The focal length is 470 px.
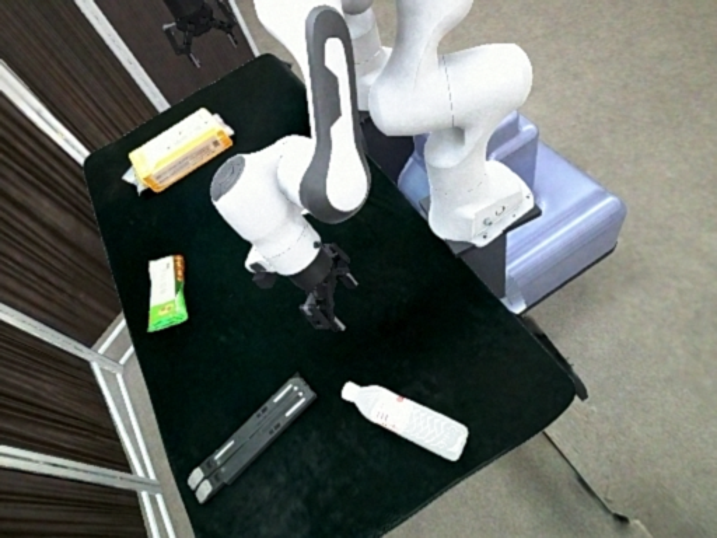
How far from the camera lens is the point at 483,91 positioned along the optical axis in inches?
27.48

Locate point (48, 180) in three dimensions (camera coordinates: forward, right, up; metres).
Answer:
(1.484, -0.981, 0.281)

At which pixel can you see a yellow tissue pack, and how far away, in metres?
(200, 143), 1.312 metres

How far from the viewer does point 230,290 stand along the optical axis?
1.095m

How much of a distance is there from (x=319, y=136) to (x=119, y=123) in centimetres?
151.2

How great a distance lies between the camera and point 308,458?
33.64 inches

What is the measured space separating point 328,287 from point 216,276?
0.455 metres

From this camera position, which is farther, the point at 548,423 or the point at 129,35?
the point at 129,35

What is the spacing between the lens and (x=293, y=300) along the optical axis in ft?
3.404

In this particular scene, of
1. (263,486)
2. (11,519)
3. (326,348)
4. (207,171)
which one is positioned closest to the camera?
(263,486)

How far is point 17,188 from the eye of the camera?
4.650 feet

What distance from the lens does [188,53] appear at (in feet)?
3.371

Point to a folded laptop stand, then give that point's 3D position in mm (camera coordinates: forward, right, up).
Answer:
(276, 411), at (902, -157, -273)

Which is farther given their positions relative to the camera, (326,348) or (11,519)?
(11,519)

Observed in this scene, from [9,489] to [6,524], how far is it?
88mm

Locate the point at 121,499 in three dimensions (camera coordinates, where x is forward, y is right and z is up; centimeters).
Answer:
(143.6, -72.6, -70.4)

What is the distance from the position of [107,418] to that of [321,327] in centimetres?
127.0

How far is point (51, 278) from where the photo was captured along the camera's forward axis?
1.591 metres

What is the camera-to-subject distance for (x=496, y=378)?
2.768ft
